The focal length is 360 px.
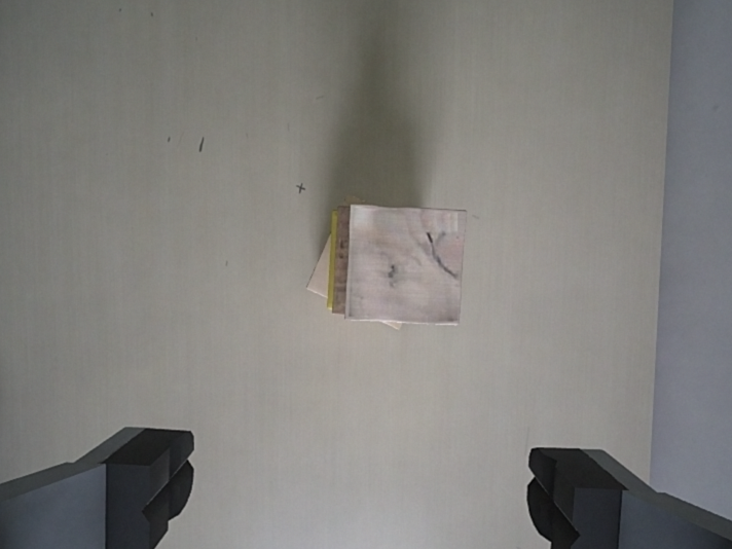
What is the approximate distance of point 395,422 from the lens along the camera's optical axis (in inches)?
14.41

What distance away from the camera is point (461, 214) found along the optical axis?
0.12 meters

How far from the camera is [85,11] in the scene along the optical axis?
0.33 m

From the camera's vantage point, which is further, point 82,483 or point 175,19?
point 175,19

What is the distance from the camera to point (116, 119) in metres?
0.34

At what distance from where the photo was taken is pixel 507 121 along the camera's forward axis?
1.171 ft

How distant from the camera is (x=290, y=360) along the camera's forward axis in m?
0.36

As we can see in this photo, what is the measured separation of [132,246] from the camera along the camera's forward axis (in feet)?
1.14

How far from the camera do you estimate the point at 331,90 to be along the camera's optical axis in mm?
348

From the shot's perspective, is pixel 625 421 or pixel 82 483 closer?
pixel 82 483

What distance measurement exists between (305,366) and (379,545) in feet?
0.67

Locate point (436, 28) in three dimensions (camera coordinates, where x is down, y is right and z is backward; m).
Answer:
(-0.239, 0.068, -0.350)

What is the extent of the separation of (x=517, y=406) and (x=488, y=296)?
0.385ft

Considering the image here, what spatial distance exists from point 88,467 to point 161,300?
32.6cm

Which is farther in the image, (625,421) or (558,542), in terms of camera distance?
(625,421)

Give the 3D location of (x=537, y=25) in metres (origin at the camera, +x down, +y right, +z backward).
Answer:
(-0.243, 0.166, -0.354)

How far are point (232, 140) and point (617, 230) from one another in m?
0.39
